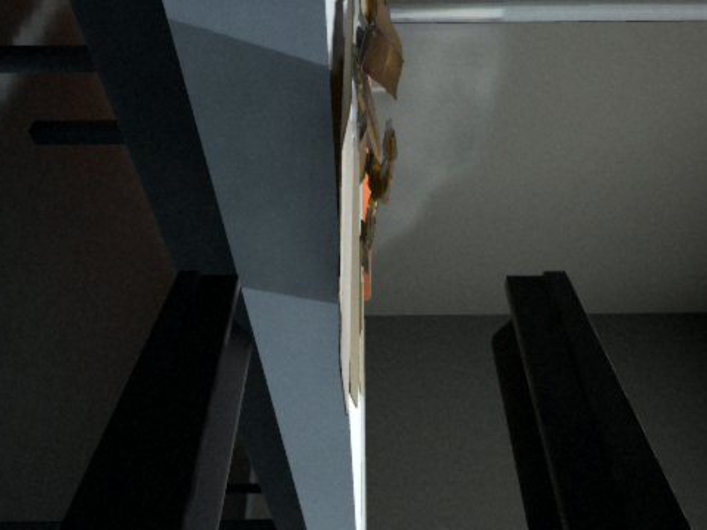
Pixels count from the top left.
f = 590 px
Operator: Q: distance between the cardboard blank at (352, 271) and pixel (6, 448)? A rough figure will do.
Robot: 133 cm
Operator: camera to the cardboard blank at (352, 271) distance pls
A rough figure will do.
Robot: 18 cm
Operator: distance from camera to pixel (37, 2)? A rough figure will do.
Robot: 137 cm
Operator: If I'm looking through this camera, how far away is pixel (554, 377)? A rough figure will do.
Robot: 10 cm
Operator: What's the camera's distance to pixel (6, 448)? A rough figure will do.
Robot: 124 cm
